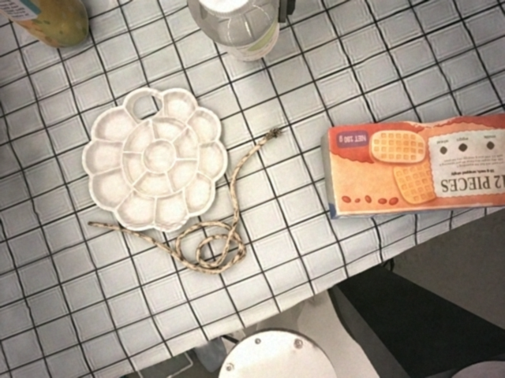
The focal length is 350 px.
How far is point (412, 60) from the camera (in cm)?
42.7
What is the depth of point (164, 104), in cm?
43.5
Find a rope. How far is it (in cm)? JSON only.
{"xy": [241, 163], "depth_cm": 42.6}
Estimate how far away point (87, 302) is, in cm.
43.6
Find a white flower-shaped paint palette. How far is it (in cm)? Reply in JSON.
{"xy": [167, 189], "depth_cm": 43.7}
